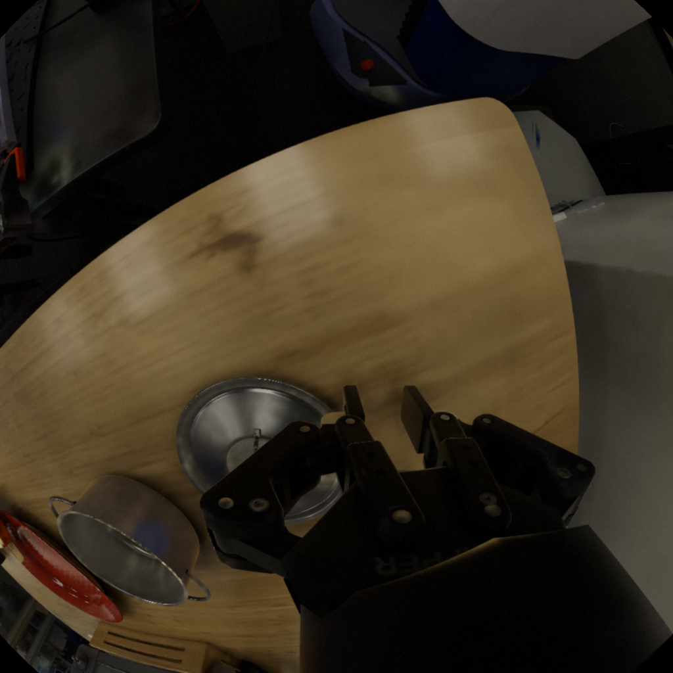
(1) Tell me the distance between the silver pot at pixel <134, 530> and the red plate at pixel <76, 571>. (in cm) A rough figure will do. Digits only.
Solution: 33
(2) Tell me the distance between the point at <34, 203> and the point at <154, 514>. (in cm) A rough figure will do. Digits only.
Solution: 31
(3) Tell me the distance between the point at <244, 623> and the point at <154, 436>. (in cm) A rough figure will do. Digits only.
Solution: 30
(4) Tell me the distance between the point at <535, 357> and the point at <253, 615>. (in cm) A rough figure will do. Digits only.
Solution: 40
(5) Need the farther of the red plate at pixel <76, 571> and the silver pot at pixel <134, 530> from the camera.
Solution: red plate
